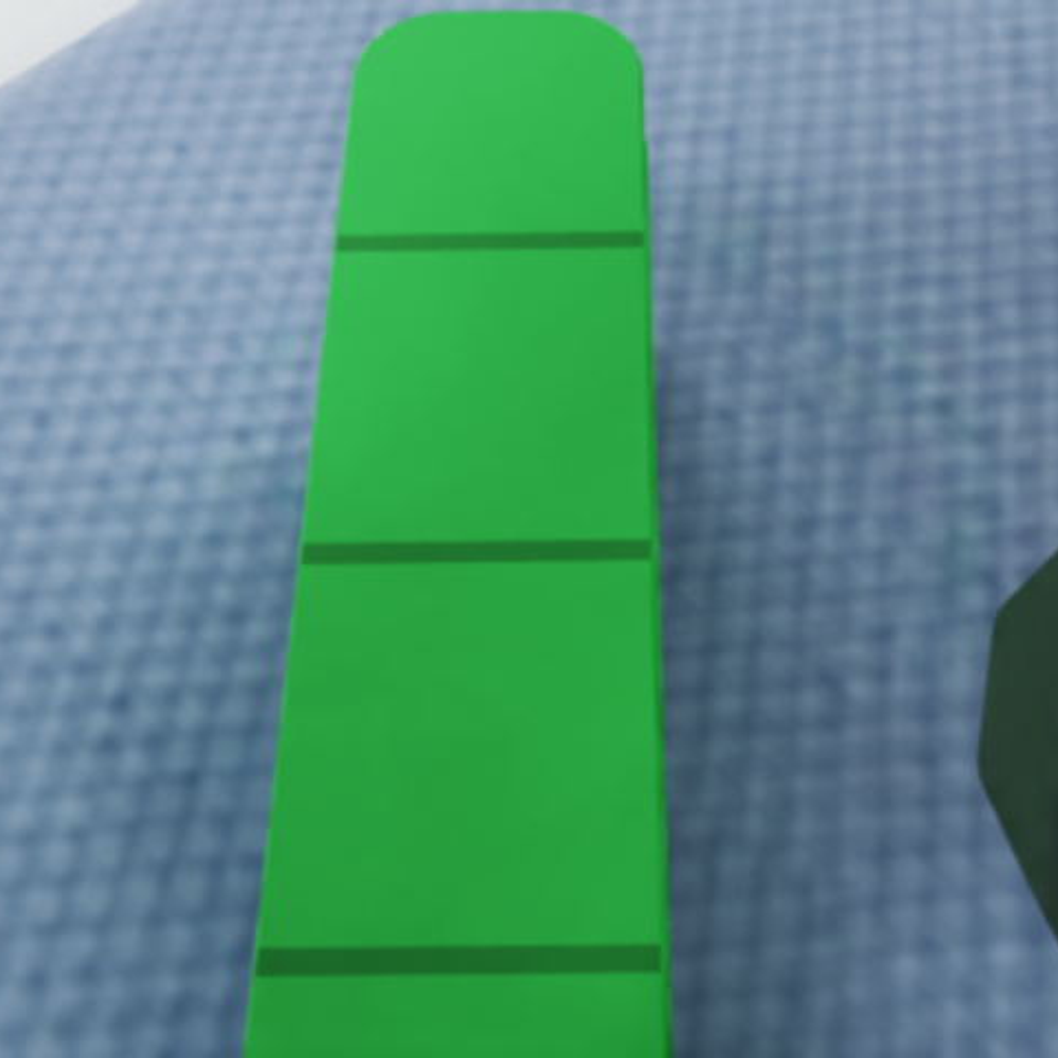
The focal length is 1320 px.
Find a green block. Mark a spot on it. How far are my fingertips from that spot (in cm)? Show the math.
Where the fingertips would meet: at (399, 684), depth ≈ 8.3 cm
Green block: at (490, 192), depth ≈ 12.7 cm
Forward = object depth - fingertip depth = 12.7 - 8.3 = 4.4 cm
Right of the fingertips ≈ 0.2 cm
Down from the fingertips ≈ -4.2 cm
Total distance = sqrt(forward^2 + right^2 + down^2) = sqrt(4.4^2 + 0.2^2 + (-4.2)^2) = 6.1 cm
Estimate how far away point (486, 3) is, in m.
0.221
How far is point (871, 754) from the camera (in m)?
0.161
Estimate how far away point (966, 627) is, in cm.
16.9
